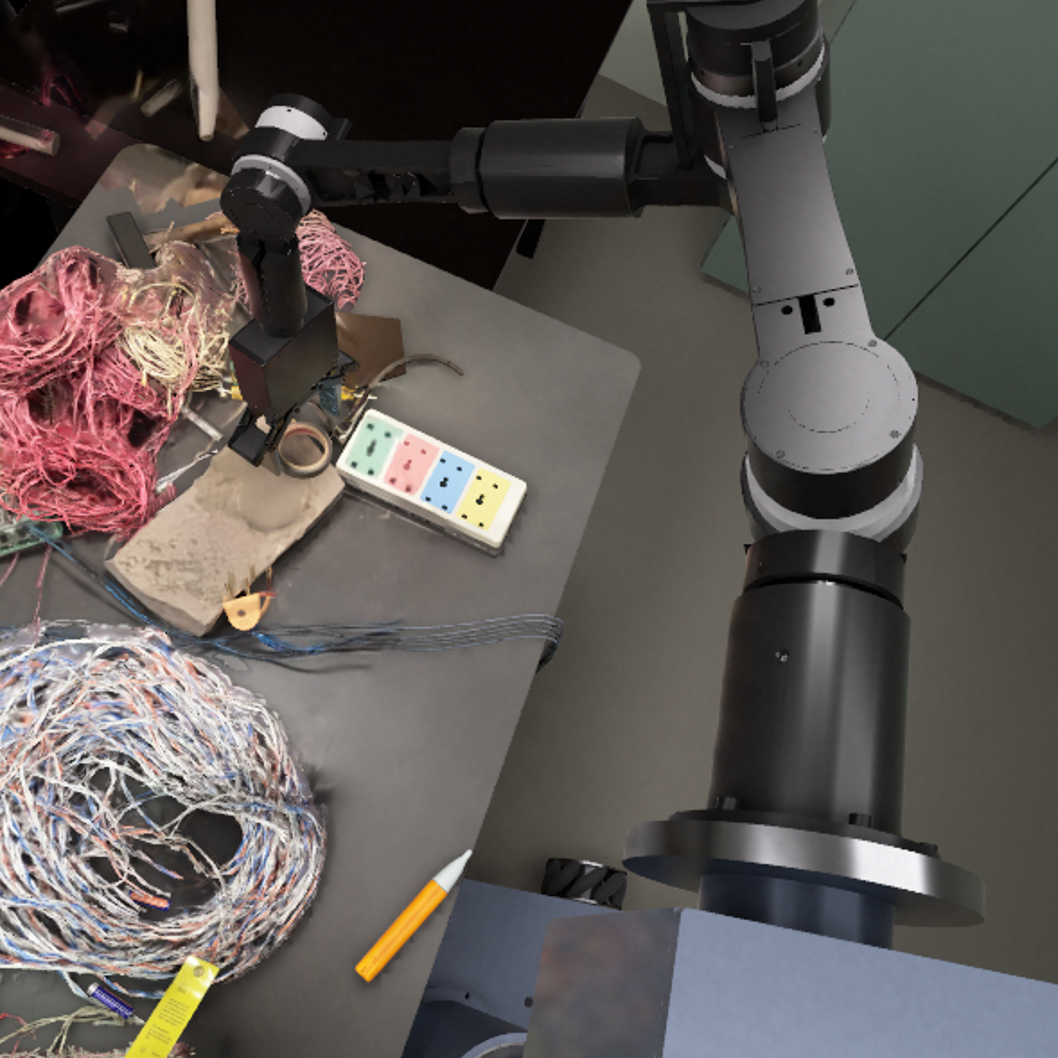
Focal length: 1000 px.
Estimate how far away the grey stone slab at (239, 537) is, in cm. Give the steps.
Actual size ≈ 11.7 cm
Opposite edges: (190, 488), (269, 567)
Size in pixels = sqrt((269 - 190)^2 + (567 - 488)^2) = 112 px
Depth = focal length * actual size / size in pixels = 1000 * 11.7 / 112 = 104.5 cm
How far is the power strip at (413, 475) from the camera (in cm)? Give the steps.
Actual size ≈ 20.3 cm
Opposite edges: (347, 443), (513, 523)
Size in pixels = sqrt((513 - 347)^2 + (523 - 443)^2) = 184 px
Depth = focal length * actual size / size in pixels = 1000 * 20.3 / 184 = 110.3 cm
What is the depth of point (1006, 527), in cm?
230.8
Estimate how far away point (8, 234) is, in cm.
179.1
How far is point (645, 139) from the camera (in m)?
0.692
